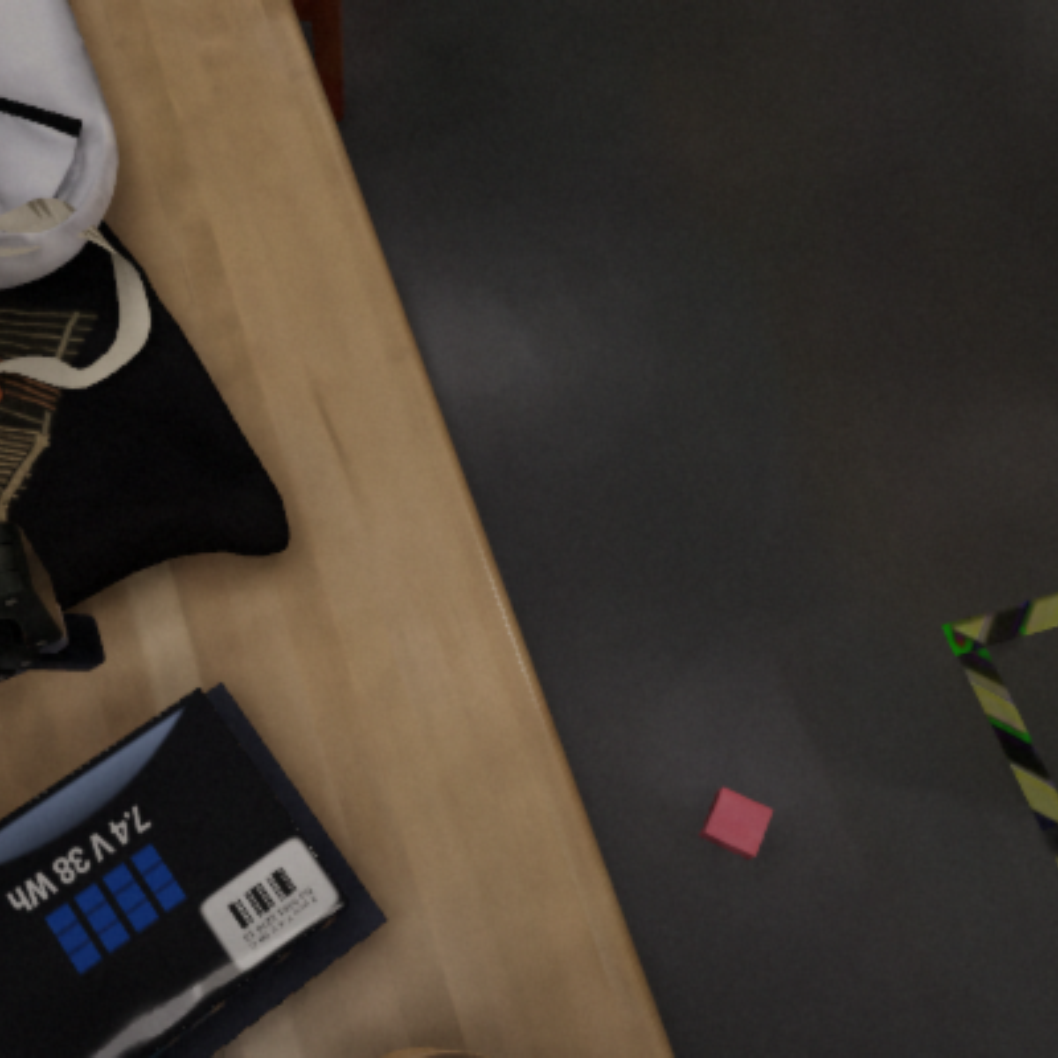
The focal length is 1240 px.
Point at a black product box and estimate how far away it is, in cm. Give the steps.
Location: (109, 874)
Endpoints: (35, 796), (191, 1028)
Size in the image = sqrt((191 - 35)**2 + (1028 - 796)**2) = 280 px
Physical size ~ 12.9 cm
Distance = focal length * physical size / size in the image = 1240 * 12.9 / 280 = 57.1 cm
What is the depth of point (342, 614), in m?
0.695
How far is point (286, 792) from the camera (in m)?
0.635
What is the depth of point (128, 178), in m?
0.791
